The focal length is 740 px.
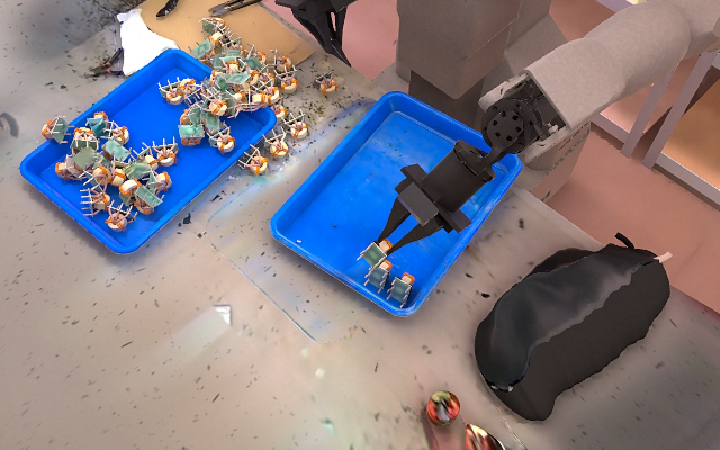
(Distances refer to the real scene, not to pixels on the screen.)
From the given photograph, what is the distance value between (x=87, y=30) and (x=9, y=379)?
0.635m

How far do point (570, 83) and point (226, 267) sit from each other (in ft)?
1.722

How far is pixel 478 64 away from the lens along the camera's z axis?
1.448 m

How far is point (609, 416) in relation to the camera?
3.070ft

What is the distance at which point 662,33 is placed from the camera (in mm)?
935

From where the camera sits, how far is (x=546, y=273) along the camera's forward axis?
3.203ft

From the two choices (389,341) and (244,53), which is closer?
(389,341)

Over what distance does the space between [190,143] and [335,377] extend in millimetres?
442

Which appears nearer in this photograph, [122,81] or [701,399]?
[701,399]

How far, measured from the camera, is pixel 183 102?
1201mm

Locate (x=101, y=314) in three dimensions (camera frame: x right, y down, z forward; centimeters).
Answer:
(-35.4, 12.2, 101.0)

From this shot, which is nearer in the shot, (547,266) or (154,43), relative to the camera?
(547,266)

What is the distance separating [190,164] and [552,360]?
606 mm

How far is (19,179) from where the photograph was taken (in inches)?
44.37

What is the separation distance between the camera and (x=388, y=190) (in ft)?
3.646

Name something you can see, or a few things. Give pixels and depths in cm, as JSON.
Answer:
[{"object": "loose choke", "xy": [254, 168], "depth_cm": 111.7}, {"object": "white cloth", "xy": [135, 35], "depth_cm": 125.8}, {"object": "black bag", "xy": [572, 344], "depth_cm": 91.7}, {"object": "coil component", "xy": [372, 251], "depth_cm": 91.5}]

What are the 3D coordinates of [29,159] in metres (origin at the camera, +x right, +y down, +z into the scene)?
(-0.496, -0.099, 1.108)

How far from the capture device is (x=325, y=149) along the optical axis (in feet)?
3.797
